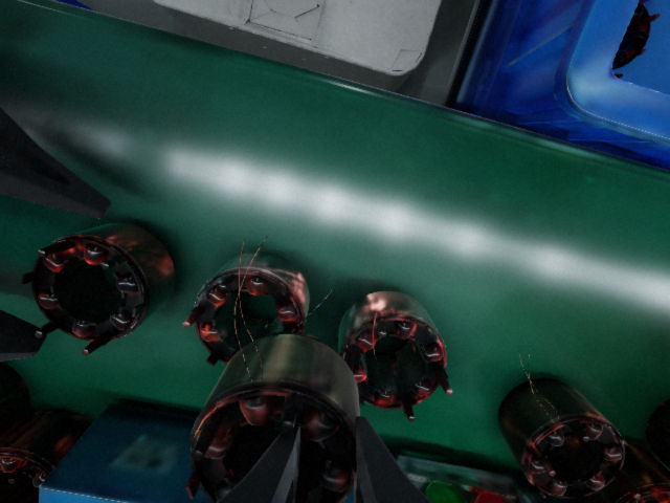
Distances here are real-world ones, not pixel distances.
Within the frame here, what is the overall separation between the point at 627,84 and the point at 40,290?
0.268m

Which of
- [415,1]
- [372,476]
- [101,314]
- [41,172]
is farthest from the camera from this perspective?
[415,1]

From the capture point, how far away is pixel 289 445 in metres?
0.085

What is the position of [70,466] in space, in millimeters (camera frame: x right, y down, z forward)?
(-120, 98, 157)

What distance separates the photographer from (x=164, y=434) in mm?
182

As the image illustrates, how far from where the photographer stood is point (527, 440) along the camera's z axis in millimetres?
169

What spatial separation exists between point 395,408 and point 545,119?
0.194m

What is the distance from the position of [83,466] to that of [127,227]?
0.111 metres

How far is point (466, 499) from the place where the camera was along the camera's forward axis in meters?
0.180

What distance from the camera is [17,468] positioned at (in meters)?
0.171

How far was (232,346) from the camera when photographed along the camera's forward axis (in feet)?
0.505

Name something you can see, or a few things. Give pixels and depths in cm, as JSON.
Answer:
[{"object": "wound stator", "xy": [576, 447], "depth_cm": 18.5}]

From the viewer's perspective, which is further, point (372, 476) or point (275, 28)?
point (275, 28)

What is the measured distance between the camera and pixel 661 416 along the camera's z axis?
7.60 inches

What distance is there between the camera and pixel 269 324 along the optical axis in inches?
7.11

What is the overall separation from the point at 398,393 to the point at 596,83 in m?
0.161

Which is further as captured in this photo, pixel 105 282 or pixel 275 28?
pixel 275 28

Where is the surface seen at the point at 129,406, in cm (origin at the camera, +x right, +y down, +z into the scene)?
(-11.5, 8.6, 19.3)
